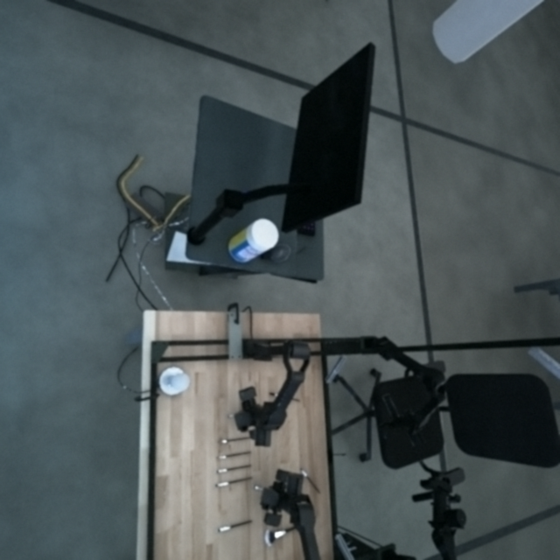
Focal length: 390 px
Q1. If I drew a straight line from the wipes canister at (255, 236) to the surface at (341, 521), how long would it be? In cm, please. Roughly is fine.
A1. 211 cm

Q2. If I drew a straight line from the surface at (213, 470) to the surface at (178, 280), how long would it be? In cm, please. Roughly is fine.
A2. 115 cm

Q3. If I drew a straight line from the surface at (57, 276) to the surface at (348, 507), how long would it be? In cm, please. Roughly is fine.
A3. 225 cm

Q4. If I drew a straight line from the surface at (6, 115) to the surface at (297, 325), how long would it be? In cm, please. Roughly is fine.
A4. 185 cm

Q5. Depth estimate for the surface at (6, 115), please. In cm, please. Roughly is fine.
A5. 202 cm

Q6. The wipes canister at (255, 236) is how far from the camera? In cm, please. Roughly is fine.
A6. 133 cm

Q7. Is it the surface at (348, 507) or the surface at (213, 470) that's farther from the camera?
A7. The surface at (348, 507)

